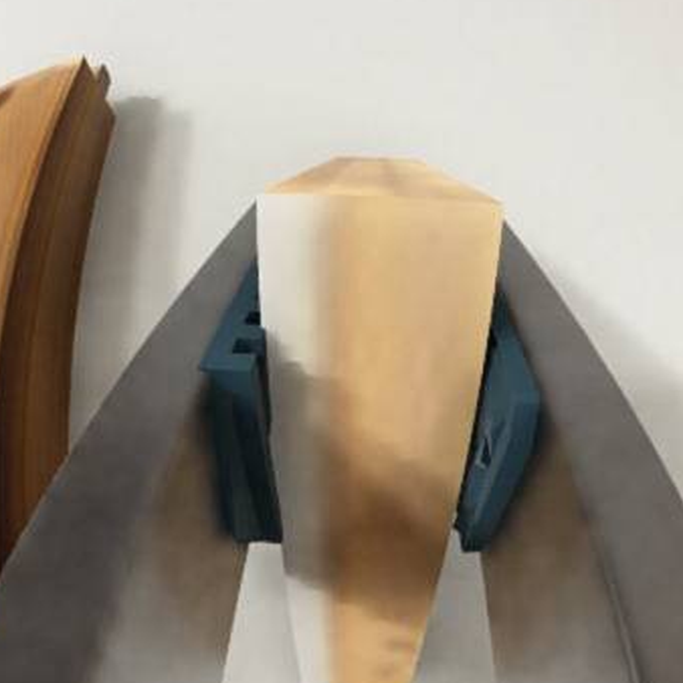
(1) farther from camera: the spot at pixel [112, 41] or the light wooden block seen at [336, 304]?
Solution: the spot at pixel [112, 41]
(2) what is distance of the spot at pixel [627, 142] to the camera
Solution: about 4.7 inches
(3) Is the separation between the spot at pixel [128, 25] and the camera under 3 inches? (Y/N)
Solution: N
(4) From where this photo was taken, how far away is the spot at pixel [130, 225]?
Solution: about 4.5 inches
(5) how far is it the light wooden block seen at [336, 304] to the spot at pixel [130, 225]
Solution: about 3.9 inches
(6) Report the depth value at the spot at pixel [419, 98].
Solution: about 5.0 inches
